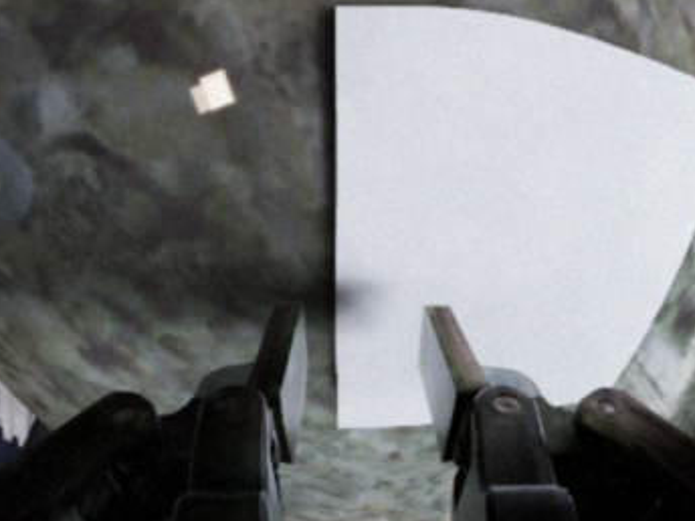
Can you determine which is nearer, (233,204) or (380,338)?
(233,204)

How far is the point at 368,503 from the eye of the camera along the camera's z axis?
8.94 inches

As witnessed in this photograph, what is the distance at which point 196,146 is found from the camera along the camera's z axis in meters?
0.09

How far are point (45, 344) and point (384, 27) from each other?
0.17 meters

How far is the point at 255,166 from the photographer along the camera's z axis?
0.302 ft

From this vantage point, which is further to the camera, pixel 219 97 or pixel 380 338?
pixel 380 338

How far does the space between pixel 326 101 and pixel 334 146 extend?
0.45 inches

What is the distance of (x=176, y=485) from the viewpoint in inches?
2.31

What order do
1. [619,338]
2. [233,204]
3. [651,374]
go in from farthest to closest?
1. [651,374]
2. [619,338]
3. [233,204]

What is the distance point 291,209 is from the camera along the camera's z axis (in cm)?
10.0

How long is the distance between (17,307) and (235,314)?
9.6cm

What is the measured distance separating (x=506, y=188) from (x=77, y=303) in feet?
0.48

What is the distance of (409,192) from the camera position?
9.6 centimetres

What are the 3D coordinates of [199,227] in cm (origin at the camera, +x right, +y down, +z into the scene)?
(-4.1, -0.9, 10.0)

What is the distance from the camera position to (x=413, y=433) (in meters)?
0.17

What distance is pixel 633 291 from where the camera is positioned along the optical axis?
0.420 ft

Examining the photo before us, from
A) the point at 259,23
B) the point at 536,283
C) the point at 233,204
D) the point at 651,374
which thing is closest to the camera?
the point at 259,23

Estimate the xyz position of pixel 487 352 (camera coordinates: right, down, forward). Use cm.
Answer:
(5.3, 3.6, 13.7)

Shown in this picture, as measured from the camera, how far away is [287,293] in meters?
0.12

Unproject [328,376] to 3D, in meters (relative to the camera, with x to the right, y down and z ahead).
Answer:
(-0.007, 0.044, 0.140)

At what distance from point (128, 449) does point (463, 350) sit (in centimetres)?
6.9

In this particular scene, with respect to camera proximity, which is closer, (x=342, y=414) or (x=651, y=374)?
(x=342, y=414)
